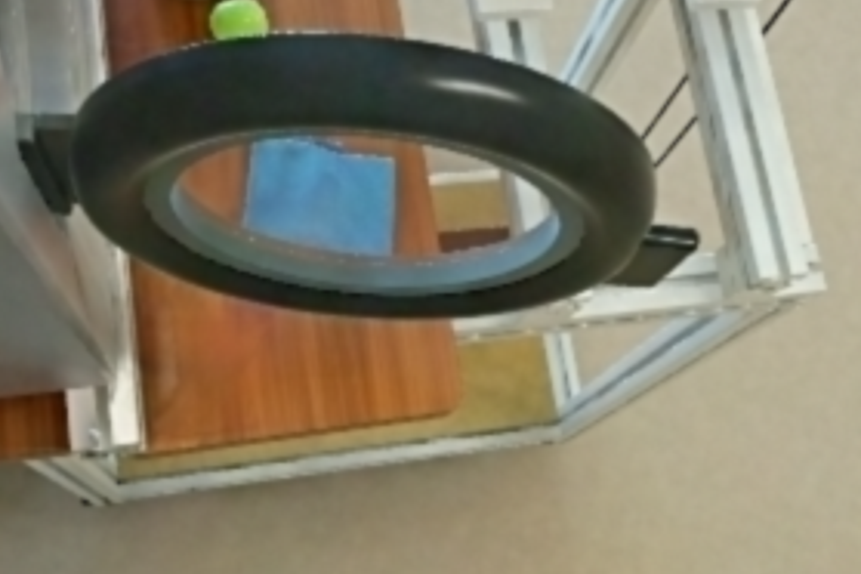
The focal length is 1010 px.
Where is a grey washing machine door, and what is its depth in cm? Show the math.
Pixel: (162, 168)
Edge pixels: (61, 175), (657, 175)
Apparent size = 657 - 61 = 596 px
Physical size ≈ 23.0 cm
Distance from the camera = focal length · physical size / apparent size = 1010 · 23.0 / 596 = 39.0 cm
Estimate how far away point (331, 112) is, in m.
0.326
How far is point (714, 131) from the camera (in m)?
0.724
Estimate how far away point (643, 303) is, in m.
0.716
